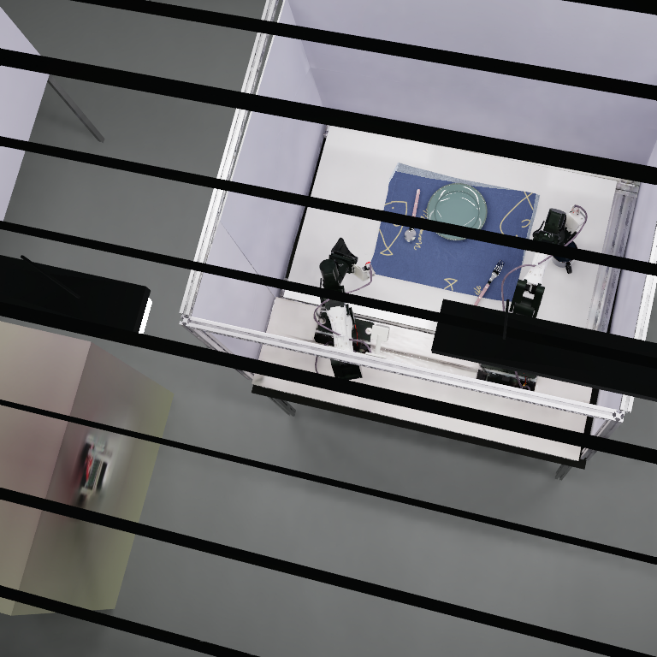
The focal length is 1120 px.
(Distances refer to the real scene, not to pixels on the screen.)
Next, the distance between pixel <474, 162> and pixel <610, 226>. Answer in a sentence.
I get 0.6 m.

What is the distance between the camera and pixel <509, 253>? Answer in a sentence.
I'd say 4.1 m.

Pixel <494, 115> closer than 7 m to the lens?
yes

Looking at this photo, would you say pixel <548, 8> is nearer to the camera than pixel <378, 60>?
yes

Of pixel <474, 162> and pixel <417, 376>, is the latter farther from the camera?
no

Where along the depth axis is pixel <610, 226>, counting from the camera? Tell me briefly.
4.1 m from the camera.

